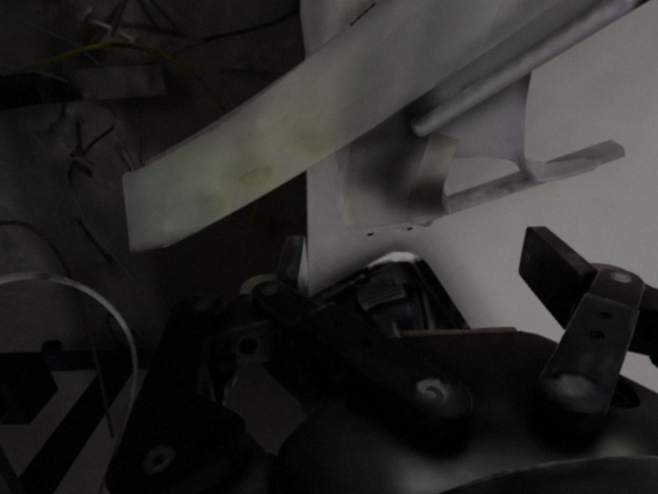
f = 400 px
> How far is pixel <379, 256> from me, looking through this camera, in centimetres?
around 31.1 centimetres
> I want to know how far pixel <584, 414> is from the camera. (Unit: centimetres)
around 6.9 centimetres
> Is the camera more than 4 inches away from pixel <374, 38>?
yes
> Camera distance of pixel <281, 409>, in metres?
around 1.459 metres
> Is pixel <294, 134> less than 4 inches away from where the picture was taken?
no
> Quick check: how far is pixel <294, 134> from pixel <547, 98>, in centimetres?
around 18.7 centimetres
